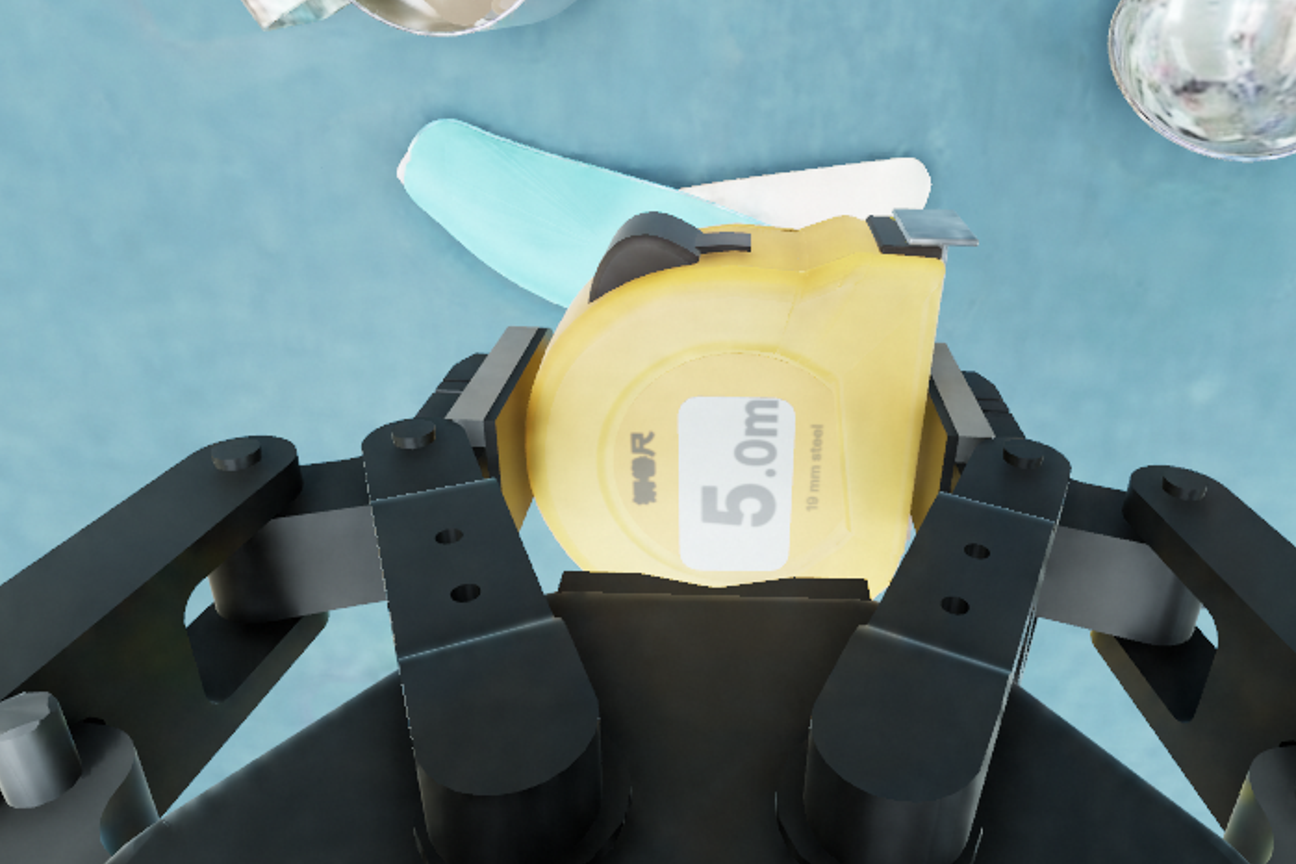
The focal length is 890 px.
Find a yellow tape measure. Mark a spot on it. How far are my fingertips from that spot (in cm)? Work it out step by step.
Where the fingertips would meet: pixel (727, 390), depth ≈ 15.4 cm
Yellow tape measure: pixel (738, 453), depth ≈ 13.1 cm
Ahead = object depth - fingertip depth = 13.1 - 15.4 = -2.3 cm
Right of the fingertips ≈ 0.3 cm
Down from the fingertips ≈ 0.9 cm
Straight-line distance = √(ahead² + right² + down²) = √((-2.3)² + 0.3² + 0.9²) = 2.5 cm
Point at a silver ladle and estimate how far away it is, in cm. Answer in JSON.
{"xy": [1252, 89], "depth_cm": 29.2}
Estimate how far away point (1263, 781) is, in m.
0.077
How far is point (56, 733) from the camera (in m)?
0.069
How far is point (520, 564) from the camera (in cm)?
7.9
